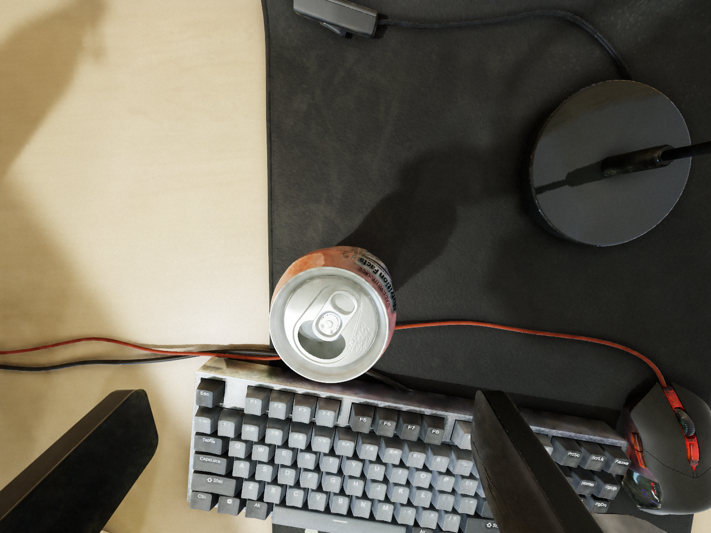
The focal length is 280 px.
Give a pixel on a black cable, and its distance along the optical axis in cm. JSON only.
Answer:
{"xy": [131, 362], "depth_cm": 24.5}

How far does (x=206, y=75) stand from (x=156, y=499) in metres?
0.390

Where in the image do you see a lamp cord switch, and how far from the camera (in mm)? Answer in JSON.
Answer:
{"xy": [363, 23], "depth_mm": 200}

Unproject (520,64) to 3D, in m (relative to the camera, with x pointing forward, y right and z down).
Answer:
(0.221, 0.131, -0.161)

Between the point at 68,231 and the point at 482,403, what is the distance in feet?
1.099

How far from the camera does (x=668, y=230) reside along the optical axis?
0.237 meters

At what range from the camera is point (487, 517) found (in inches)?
9.33

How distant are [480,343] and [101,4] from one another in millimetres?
419

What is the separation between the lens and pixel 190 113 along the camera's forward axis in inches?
9.10

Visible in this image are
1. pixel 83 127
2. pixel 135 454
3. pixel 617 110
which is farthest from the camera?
pixel 83 127

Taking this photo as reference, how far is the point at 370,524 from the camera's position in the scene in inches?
9.31

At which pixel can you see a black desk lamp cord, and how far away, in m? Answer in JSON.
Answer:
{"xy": [626, 71], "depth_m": 0.218}

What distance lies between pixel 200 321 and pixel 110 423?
206mm

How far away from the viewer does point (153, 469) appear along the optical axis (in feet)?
0.873

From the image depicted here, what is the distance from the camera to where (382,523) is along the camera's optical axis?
0.237 m

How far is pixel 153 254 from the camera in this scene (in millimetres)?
244

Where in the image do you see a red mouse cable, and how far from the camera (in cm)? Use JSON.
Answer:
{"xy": [649, 362], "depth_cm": 24.2}

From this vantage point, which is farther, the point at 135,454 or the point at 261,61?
the point at 261,61

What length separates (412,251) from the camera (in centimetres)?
24.0

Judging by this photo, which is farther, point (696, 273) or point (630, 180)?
point (696, 273)

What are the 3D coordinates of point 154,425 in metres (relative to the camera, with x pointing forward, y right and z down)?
(0.077, -0.055, 0.044)
